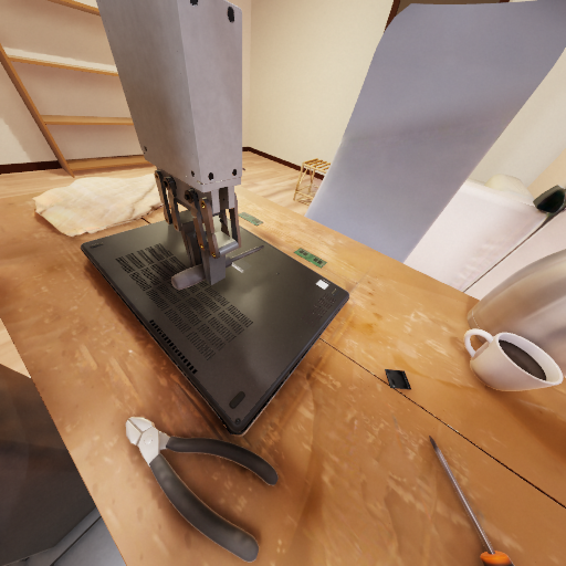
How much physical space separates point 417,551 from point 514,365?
215mm

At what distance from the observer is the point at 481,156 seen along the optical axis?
0.46 m

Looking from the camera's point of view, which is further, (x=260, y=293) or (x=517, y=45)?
(x=517, y=45)

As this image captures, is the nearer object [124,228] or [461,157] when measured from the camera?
[124,228]

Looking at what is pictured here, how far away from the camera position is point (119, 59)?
134 mm

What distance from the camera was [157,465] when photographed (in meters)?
0.16

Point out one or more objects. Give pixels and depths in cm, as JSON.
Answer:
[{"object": "white coffee mug", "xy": [533, 368], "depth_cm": 24.6}, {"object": "black side cutters", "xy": [227, 532], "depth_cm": 14.1}, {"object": "grey panel", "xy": [447, 55], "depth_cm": 44.0}]

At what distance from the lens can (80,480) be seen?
27.7 centimetres

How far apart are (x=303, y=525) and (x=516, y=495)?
0.711 ft

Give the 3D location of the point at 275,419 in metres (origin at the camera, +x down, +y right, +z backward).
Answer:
(0.146, -0.008, -0.208)

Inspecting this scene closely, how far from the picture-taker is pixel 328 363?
260mm

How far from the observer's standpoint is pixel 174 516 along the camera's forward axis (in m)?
0.15

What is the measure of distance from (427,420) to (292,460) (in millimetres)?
166

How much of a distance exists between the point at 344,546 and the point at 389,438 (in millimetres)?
96

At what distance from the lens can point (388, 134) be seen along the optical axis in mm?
562

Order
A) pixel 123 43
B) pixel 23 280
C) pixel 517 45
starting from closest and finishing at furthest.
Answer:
pixel 123 43 < pixel 23 280 < pixel 517 45

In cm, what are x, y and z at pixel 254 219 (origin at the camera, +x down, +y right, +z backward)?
(-16.3, -7.2, -49.9)

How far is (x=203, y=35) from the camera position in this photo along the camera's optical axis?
0.336ft
